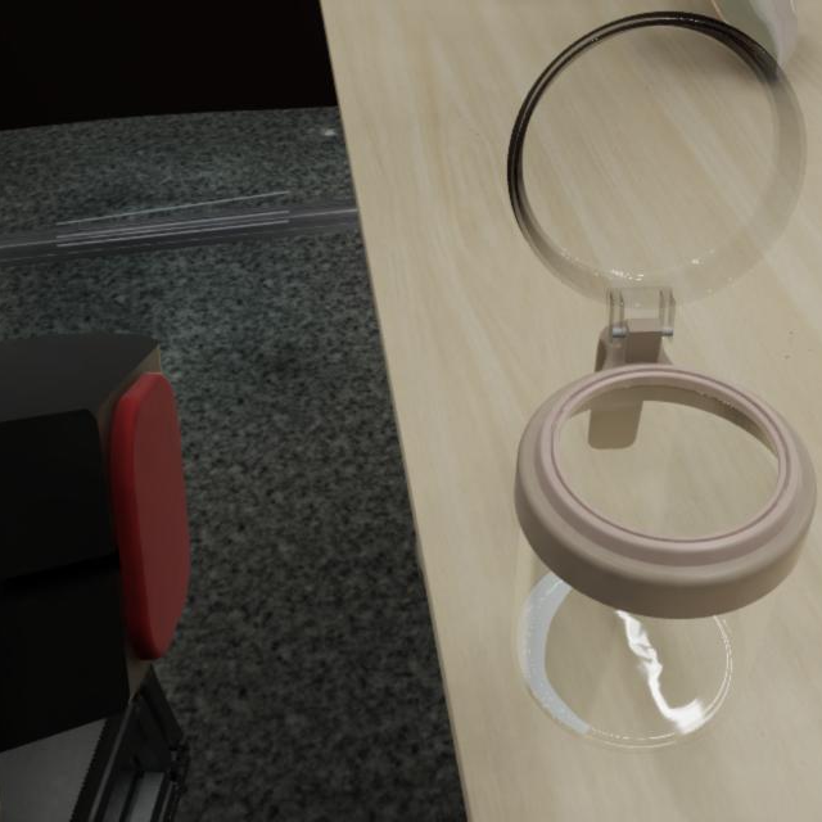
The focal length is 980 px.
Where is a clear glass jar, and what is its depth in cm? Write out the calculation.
Pixel: (677, 183)
Edges: (659, 11), (665, 752)
Size in the image = sqrt((665 - 659)^2 + (752 - 11)^2) = 741 px
Physical size: about 20.4 cm
Depth = focal length * physical size / size in the image = 980 * 20.4 / 741 = 27.0 cm
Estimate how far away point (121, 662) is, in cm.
11.6
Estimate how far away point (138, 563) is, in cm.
11.6
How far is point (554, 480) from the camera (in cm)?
24.8
